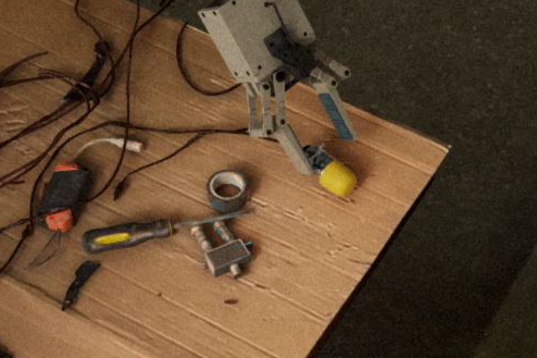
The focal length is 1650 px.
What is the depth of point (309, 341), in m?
1.562
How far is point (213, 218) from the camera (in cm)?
163.4
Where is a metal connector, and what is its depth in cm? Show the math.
Location: (221, 261)
Endpoints: (191, 230), (242, 266)
Size in the image = sqrt((242 - 191)**2 + (266 - 230)**2) = 62 px
Actual size ~ 6.3 cm
Depth = focal length * actual size / size in the image = 1650 * 6.3 / 62 = 167.7 cm
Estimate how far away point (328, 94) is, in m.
1.631
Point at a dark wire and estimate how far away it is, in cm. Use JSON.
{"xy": [92, 128], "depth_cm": 171.0}
